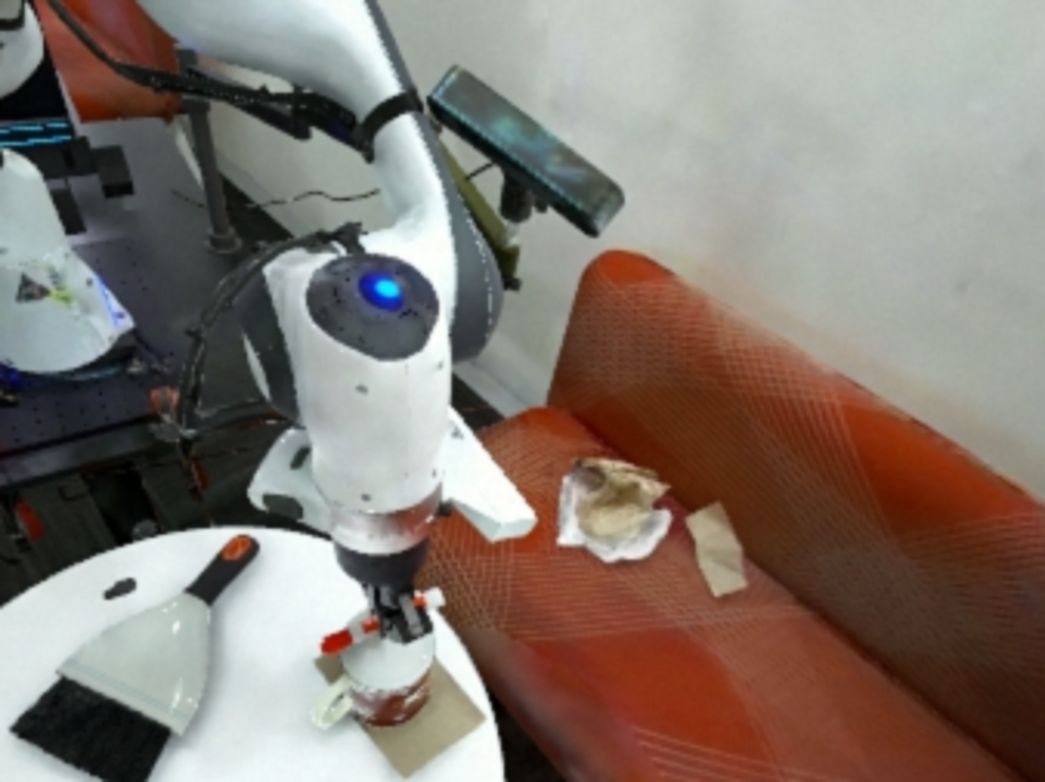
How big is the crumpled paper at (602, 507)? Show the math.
Real span ≈ 20.8 cm
Endpoints: (560, 494), (667, 527)
Span in the image = √((667 - 560)² + (527 - 494)²) = 112 px
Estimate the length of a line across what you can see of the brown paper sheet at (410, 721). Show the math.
Real span ≈ 10.4 cm
Endpoints: (377, 746), (460, 687)
Span in the image = √((460 - 377)² + (746 - 687)²) = 102 px
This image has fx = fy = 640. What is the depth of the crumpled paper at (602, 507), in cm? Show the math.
Depth = focal length × real span / span in the image = 640 × 20.8 / 112 = 118.9 cm
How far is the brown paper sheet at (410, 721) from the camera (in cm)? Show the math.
Depth = focal length × real span / span in the image = 640 × 10.4 / 102 = 65.3 cm
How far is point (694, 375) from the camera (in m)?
1.139
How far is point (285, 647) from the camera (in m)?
0.703
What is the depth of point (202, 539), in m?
0.784
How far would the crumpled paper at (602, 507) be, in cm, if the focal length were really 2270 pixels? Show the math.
Depth = focal length × real span / span in the image = 2270 × 20.8 / 112 = 421.6 cm
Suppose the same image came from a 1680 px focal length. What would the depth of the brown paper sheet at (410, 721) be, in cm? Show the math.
Depth = focal length × real span / span in the image = 1680 × 10.4 / 102 = 171.3 cm
